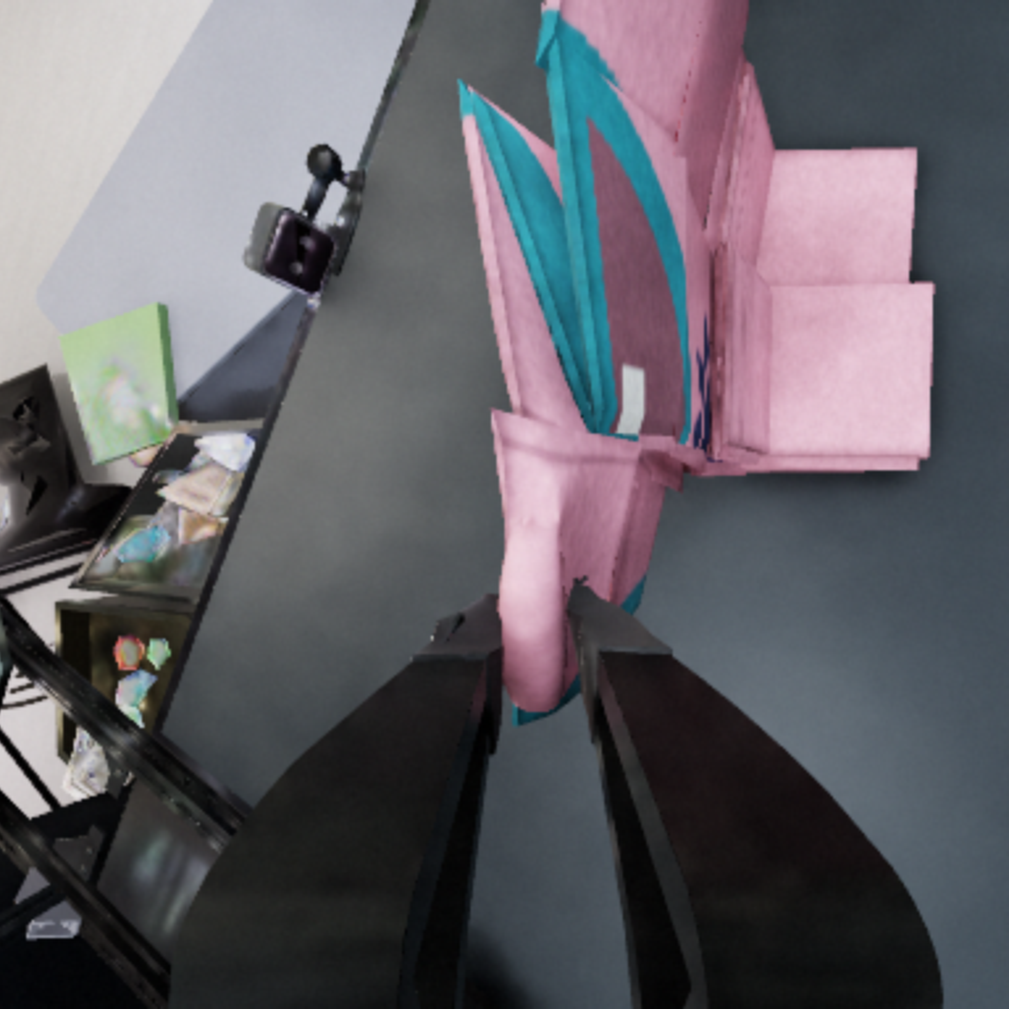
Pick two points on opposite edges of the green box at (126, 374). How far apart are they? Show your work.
Real size ~ 26.4 cm
Opposite edges: (111, 318), (146, 448)
Size in pixels = sqrt((146 - 111)**2 + (448 - 318)**2) = 135 px
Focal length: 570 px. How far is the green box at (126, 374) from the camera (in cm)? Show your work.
Distance = focal length * real size / size in pixels = 570 * 26.4 / 135 = 111.5 cm
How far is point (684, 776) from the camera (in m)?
0.064
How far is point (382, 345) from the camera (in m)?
0.401
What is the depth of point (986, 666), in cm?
28.7
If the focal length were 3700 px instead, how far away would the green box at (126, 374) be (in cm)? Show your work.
Distance = focal length * real size / size in pixels = 3700 * 26.4 / 135 = 723.6 cm
